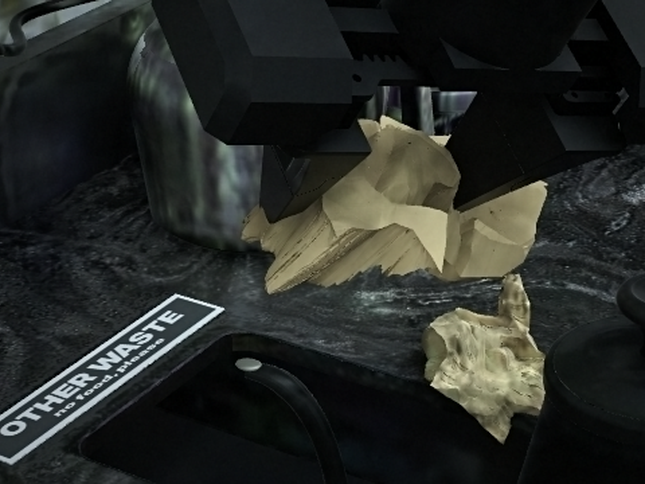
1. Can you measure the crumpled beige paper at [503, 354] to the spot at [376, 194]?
33.3 cm
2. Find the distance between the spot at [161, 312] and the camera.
101.3 cm
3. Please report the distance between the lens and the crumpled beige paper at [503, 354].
91.0 cm
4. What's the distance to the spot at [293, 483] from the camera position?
120.2 cm
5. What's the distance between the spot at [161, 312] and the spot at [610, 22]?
47.4 cm
